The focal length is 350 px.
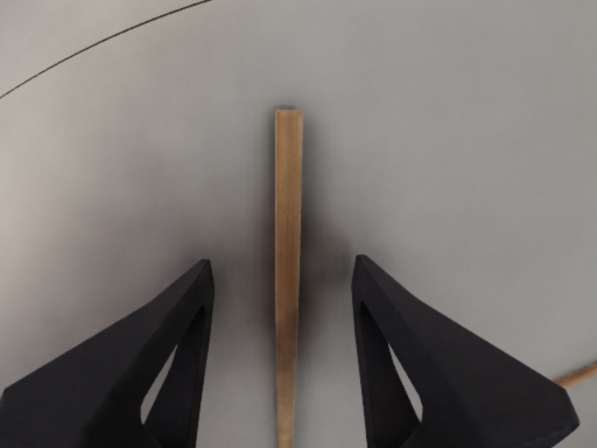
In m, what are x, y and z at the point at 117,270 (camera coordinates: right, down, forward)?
(-0.068, 0.018, 0.118)

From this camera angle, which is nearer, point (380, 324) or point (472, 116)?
point (380, 324)

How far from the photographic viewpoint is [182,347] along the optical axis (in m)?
0.094

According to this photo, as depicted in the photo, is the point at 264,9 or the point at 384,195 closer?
the point at 264,9

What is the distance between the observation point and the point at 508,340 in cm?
13.6

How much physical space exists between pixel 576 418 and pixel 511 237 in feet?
0.317

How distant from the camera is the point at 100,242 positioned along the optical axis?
0.114 meters

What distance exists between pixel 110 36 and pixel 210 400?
0.151 m

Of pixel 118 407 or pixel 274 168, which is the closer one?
pixel 118 407

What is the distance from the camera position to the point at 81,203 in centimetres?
10.9

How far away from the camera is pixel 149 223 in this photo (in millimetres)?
112

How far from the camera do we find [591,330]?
0.462 feet

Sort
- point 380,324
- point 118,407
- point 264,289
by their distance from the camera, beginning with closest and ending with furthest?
point 118,407 < point 380,324 < point 264,289

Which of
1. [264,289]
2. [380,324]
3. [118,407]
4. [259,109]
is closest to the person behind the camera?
[118,407]

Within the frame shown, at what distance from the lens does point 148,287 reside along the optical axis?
0.120 metres

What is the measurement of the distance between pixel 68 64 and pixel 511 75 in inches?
6.00

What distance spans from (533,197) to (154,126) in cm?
13.8

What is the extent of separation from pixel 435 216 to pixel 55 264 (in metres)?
0.146

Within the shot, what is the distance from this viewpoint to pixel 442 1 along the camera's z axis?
90 mm

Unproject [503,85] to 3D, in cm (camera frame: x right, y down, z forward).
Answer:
(7.1, -4.7, 9.9)

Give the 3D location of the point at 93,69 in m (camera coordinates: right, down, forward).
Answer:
(-0.067, -0.051, 0.093)

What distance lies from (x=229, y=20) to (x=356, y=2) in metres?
0.039

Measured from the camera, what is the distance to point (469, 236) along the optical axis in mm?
118
